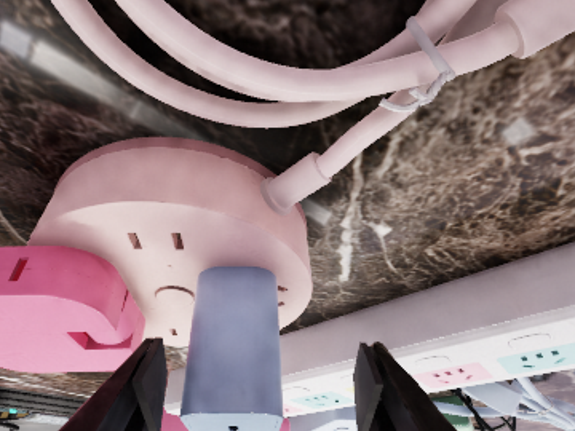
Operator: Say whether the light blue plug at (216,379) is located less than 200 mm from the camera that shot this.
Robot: yes
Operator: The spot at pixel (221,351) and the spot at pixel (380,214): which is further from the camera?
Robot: the spot at pixel (380,214)
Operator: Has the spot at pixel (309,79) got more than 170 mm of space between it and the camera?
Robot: no
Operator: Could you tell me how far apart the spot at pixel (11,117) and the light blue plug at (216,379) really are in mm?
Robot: around 97 mm
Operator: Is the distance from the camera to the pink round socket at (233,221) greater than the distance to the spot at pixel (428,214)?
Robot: no
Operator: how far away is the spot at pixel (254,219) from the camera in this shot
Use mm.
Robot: around 95 mm
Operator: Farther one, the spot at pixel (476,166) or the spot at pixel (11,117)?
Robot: the spot at pixel (476,166)
